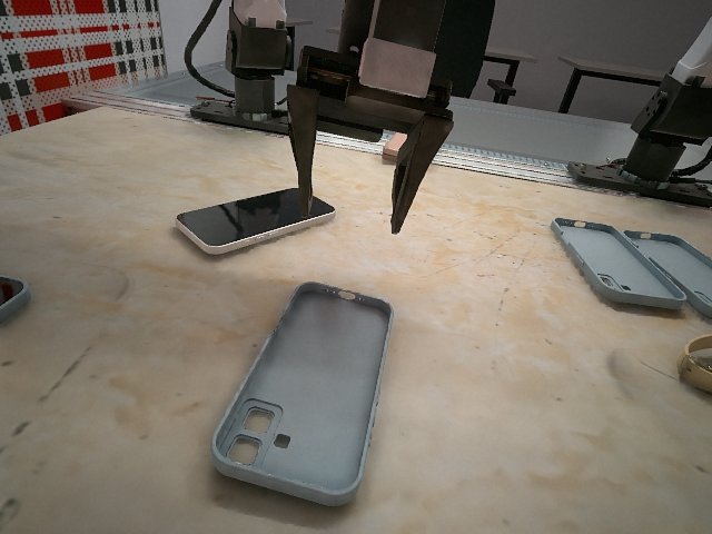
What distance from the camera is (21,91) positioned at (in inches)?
23.81

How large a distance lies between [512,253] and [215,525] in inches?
13.50

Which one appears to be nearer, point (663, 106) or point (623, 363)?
point (623, 363)

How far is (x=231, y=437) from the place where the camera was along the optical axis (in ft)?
0.674

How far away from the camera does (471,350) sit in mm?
284

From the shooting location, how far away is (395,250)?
1.267ft

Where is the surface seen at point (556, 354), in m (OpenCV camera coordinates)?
(0.144, 0.062, 0.291)

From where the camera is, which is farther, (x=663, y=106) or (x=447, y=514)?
(x=663, y=106)

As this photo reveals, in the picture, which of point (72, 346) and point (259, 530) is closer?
point (259, 530)

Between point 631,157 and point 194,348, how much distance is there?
64.7 centimetres

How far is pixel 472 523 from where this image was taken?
188mm

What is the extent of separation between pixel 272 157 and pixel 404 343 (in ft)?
1.223

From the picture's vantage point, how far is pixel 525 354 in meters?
0.287

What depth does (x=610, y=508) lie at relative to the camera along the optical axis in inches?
7.92

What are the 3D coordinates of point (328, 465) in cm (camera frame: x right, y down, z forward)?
(-1.3, 9.8, 20.0)

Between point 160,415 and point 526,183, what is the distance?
551mm

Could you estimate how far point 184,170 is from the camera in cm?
48.6
